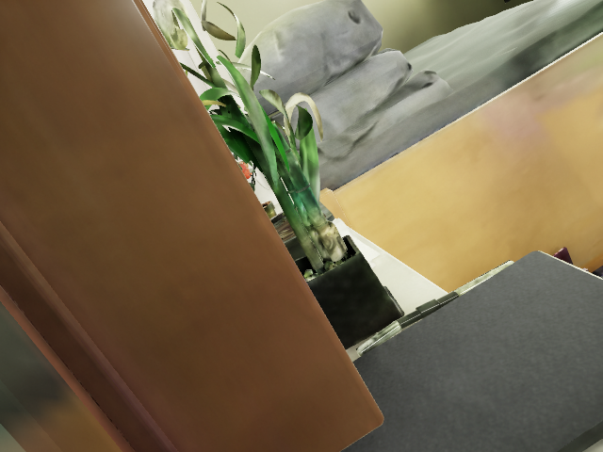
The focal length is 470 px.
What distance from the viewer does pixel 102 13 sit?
17.6 centimetres

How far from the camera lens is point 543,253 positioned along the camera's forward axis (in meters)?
0.351

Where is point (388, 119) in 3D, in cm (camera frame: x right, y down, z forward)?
(23.1, -28.4, 125.9)

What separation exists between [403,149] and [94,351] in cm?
110.3

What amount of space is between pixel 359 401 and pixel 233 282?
9.0 cm

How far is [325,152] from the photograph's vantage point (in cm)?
125.2

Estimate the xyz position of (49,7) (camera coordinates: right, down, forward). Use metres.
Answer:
(-0.091, -0.079, 0.172)

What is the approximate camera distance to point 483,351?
11.67 inches

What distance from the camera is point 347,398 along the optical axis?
0.234 metres

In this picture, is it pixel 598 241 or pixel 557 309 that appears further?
pixel 598 241

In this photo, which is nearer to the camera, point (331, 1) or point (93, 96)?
point (93, 96)

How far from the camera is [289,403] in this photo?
22.7 cm

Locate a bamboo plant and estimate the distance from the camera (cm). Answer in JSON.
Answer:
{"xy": [364, 298], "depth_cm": 38.0}

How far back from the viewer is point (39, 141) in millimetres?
180

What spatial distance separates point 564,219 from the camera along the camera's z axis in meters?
1.311

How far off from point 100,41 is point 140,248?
0.081 metres

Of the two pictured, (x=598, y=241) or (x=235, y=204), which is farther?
(x=598, y=241)

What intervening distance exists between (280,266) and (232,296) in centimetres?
2.5
